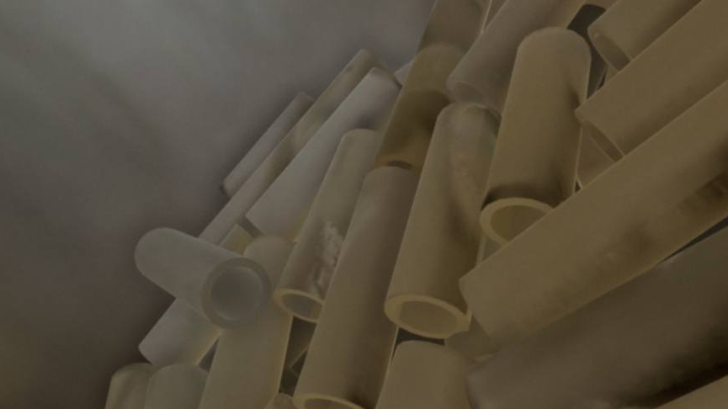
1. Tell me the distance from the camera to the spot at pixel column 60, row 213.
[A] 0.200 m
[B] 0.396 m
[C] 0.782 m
[A] 0.200 m
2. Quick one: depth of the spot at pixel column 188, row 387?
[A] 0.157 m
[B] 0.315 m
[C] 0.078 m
[A] 0.157 m
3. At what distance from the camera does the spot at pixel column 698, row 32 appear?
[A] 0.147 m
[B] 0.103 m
[B] 0.103 m
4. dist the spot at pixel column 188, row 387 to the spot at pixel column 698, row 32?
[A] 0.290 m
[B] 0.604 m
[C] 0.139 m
[C] 0.139 m
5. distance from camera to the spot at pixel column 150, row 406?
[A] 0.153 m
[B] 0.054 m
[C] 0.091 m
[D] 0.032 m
[A] 0.153 m
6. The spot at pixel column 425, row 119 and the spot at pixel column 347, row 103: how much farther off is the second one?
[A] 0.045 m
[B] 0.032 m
[B] 0.032 m
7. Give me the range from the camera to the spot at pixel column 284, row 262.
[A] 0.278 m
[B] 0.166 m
[B] 0.166 m
